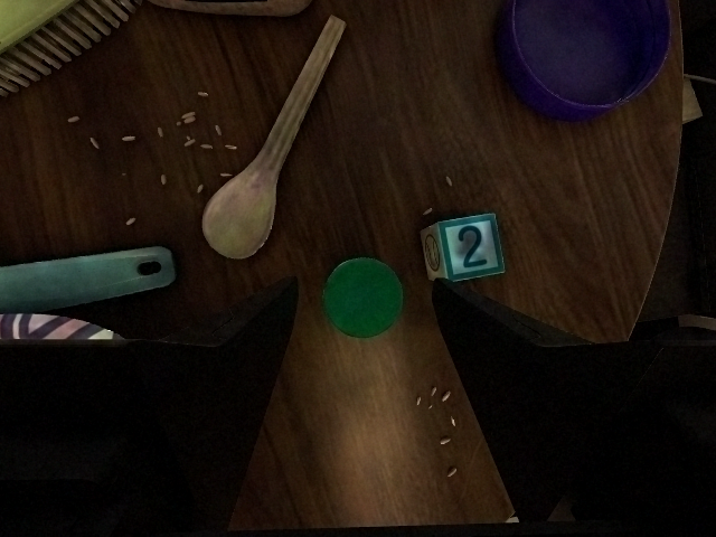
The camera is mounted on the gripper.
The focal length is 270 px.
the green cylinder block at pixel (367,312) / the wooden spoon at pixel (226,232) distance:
10 cm
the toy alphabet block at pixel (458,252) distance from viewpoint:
13 cm
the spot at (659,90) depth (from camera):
17 cm
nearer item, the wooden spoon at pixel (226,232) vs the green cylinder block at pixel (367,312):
the green cylinder block
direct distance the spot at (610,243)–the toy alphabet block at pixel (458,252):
12 cm
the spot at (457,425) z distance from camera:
16 cm
